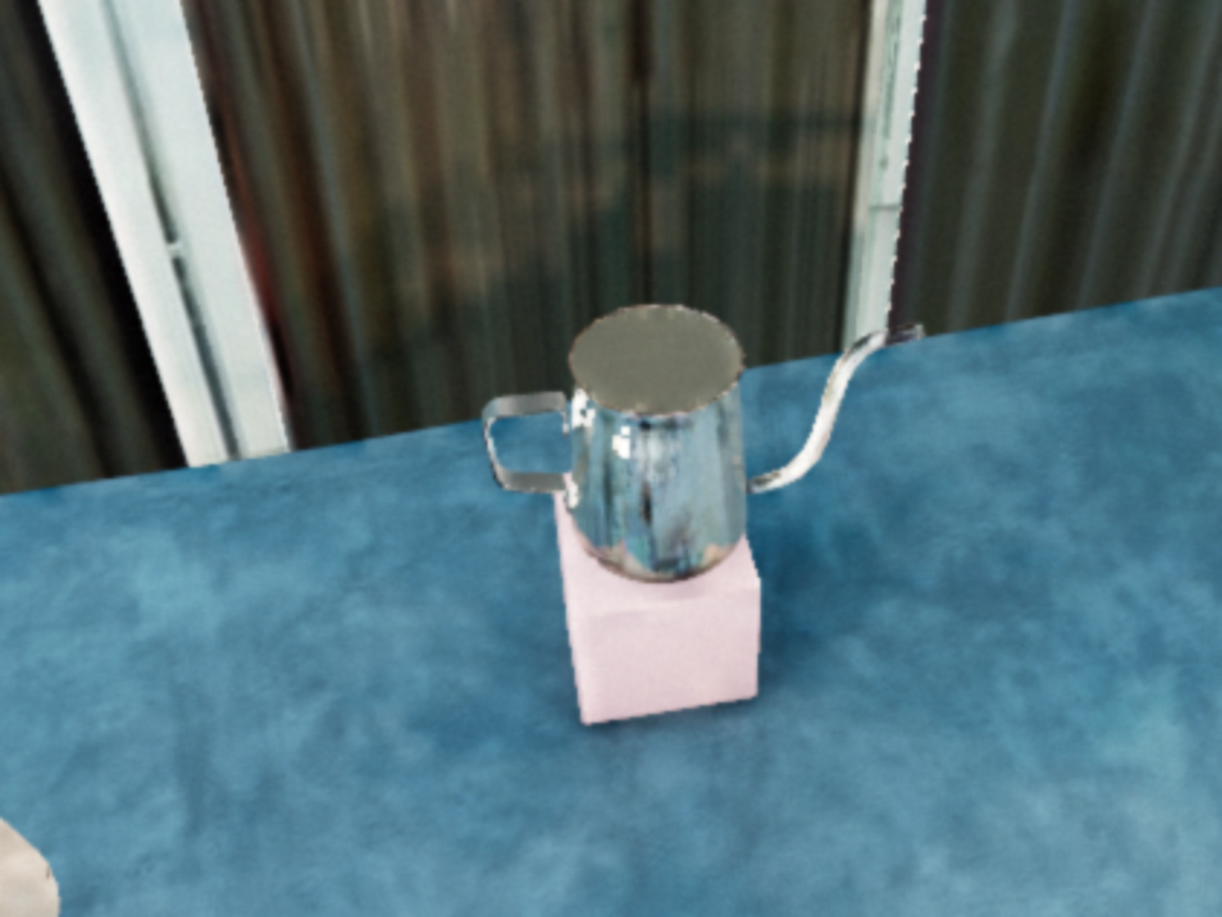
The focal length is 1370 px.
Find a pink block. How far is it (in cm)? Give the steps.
Position in the image: (683, 648)
Edges: (566, 609), (760, 587)
Apparent span = sqrt((760 - 566)^2 + (609 - 587)^2) = 195 px
Real span ≈ 7.3 cm
Depth = focal length * real span / apparent span = 1370 * 7.3 / 195 = 51.3 cm
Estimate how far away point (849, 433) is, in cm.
67.3
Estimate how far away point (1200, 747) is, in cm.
52.9
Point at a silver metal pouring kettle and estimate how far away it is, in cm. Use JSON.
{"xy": [637, 506], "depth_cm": 49.1}
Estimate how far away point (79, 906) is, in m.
0.483
